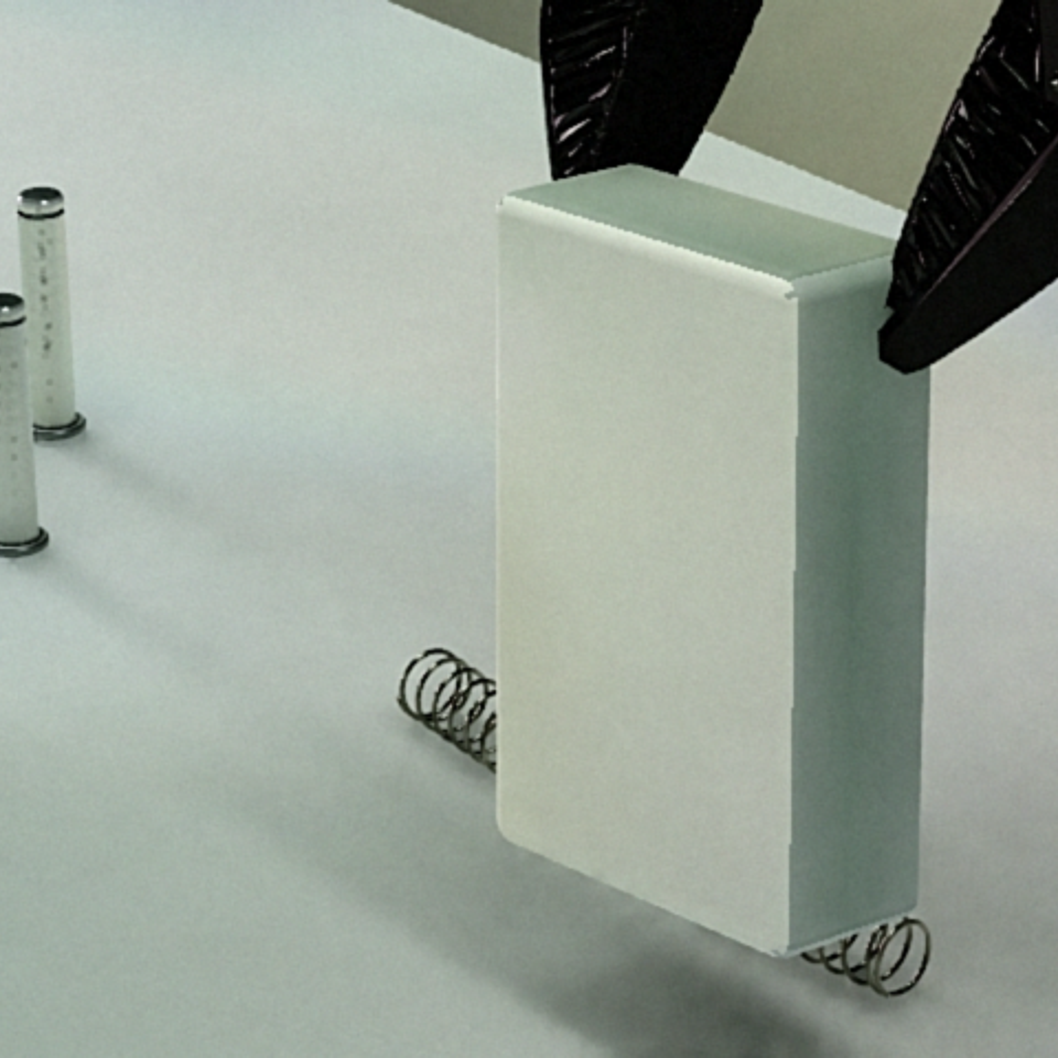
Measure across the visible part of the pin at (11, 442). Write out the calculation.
Actual size ≈ 5.9 cm
Endpoints: (9, 293), (14, 557)
Size in the image = sqrt((14 - 9)^2 + (557 - 293)^2) = 264 px
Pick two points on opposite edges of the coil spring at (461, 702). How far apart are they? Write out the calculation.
Actual size ≈ 1.6 cm
Endpoints: (439, 735), (482, 673)
Size in the image = sqrt((482 - 439)^2 + (735 - 673)^2) = 75 px
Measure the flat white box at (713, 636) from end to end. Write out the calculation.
Actual size ≈ 13.0 cm
Endpoints: (713, 187), (713, 929)
Size in the image = 929 - 187 = 742 px
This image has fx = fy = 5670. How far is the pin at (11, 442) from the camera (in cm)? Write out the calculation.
Distance from the camera = focal length * actual size / size in the image = 5670 * 5.9 / 264 = 126.7 cm
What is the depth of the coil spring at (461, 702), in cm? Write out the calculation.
Distance from the camera = focal length * actual size / size in the image = 5670 * 1.6 / 75 = 121.0 cm
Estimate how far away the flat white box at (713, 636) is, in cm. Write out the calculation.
Distance from the camera = focal length * actual size / size in the image = 5670 * 13.0 / 742 = 99.3 cm
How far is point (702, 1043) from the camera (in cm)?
103.0
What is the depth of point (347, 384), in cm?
132.3
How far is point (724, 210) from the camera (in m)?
0.986
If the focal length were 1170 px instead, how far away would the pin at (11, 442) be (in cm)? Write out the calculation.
Distance from the camera = focal length * actual size / size in the image = 1170 * 5.9 / 264 = 26.1 cm
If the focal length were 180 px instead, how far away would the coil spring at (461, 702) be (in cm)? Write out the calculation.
Distance from the camera = focal length * actual size / size in the image = 180 * 1.6 / 75 = 3.8 cm
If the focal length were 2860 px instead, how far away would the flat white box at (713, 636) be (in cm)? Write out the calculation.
Distance from the camera = focal length * actual size / size in the image = 2860 * 13.0 / 742 = 50.1 cm
